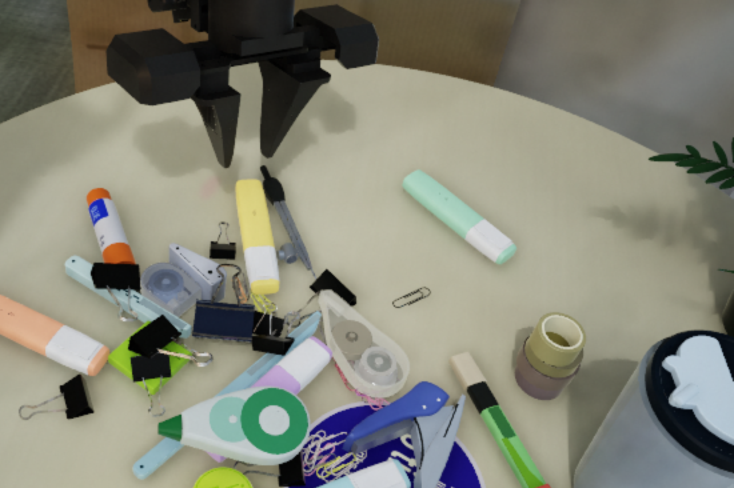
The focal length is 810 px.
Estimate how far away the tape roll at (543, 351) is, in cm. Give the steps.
Actual size ≈ 3.7 cm
Edges: (543, 361), (572, 317)
Apparent size = sqrt((572 - 543)^2 + (361 - 317)^2) = 53 px
Distance = focal length * actual size / apparent size = 810 * 3.7 / 53 = 56.5 cm
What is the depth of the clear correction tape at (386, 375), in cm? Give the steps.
Actual size ≈ 7.5 cm
Edges: (323, 322), (402, 387)
Apparent size = sqrt((402 - 323)^2 + (387 - 322)^2) = 102 px
Distance = focal length * actual size / apparent size = 810 * 7.5 / 102 = 59.6 cm
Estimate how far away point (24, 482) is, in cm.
49.2
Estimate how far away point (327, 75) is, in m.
0.572
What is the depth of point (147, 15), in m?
1.150
